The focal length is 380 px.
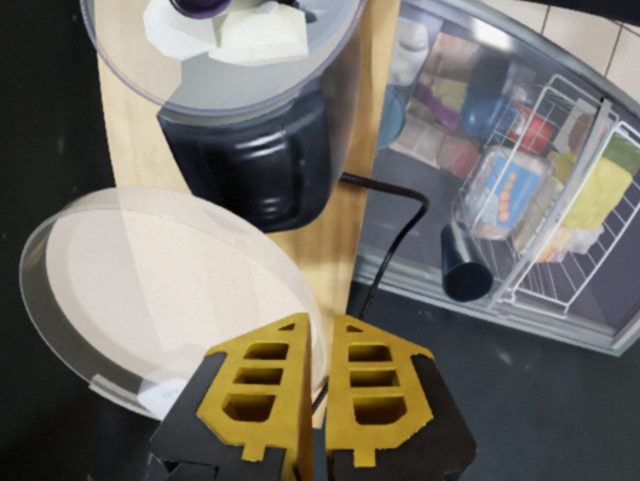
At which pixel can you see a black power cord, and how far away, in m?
[411,193], 0.258 m

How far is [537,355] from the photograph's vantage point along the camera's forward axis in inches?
29.31

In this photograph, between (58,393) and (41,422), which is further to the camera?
(58,393)

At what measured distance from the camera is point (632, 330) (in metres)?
0.720

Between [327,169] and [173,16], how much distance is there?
86mm

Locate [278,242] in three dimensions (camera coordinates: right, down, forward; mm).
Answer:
(-31, 2, 281)

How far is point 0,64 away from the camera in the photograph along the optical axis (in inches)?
5.40

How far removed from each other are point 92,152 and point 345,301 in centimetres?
23.5

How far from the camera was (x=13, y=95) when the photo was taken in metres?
0.154

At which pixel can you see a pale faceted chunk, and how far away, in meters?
(242, 43), 0.130 meters

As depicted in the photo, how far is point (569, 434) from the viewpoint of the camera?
0.589 meters

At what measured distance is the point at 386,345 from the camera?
0.312 ft

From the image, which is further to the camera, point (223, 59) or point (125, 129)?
point (125, 129)

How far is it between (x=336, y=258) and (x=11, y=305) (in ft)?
0.760

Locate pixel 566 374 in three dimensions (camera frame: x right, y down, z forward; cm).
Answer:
(57.4, 31.6, 71.9)

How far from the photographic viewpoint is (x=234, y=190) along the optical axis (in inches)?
5.04

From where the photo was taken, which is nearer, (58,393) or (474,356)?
(58,393)

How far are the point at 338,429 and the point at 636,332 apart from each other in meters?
1.086

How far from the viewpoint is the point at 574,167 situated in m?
0.567
